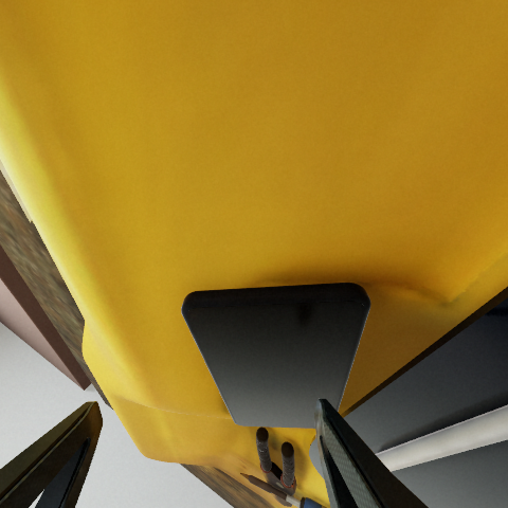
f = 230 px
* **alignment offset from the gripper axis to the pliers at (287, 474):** Right: 7.0 cm, then down: 23.6 cm.
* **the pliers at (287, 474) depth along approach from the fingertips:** 9.6 cm.
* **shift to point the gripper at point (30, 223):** Left: 23.9 cm, then up: 3.7 cm.
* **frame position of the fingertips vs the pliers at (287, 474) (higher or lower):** Higher.
